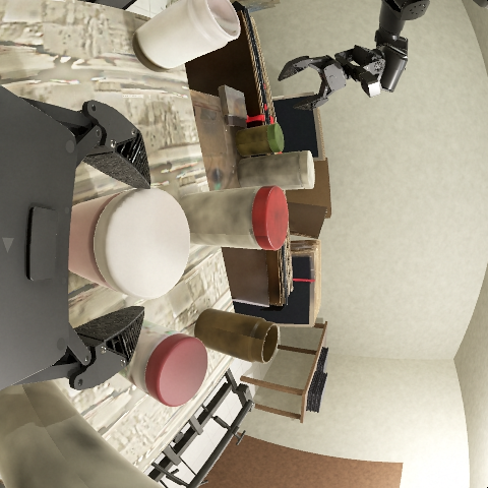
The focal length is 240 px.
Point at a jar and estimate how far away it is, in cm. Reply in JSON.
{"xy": [291, 168], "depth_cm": 57.4}
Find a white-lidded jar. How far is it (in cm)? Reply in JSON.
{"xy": [138, 246], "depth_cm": 17.5}
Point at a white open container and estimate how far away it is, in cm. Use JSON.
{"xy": [195, 24], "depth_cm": 22.1}
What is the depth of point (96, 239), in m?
0.156
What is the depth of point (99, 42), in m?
0.219
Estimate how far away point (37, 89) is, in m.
0.170
